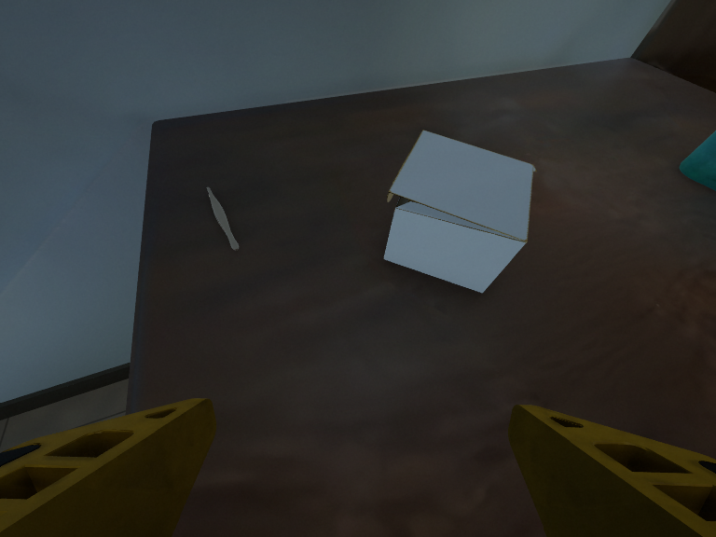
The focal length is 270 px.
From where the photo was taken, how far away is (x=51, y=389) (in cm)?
76.7

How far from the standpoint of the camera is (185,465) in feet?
0.245

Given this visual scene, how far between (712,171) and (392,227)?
410mm

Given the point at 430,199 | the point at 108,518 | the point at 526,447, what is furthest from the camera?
the point at 430,199

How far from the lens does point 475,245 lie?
192mm

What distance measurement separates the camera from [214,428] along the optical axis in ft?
0.287

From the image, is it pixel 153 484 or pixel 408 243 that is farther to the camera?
pixel 408 243

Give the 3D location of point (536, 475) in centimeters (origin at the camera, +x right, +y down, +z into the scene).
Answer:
(4.8, 5.6, 7.2)

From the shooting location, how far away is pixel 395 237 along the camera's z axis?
0.710ft

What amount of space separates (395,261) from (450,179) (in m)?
0.080

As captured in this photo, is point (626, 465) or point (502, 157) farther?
point (502, 157)

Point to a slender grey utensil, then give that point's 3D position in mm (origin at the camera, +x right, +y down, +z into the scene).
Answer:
(214, 204), at (-141, -63, 264)

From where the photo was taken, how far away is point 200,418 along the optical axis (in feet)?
0.264

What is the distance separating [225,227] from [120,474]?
0.744 feet

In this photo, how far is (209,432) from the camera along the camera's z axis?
3.34 inches

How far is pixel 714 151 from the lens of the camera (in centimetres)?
30.8

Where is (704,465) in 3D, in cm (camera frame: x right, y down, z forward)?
(6.8, 3.9, 5.3)

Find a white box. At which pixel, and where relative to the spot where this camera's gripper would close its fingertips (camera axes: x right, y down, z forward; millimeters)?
[477,238], offset (82, -68, 100)

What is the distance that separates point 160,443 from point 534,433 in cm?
9.6
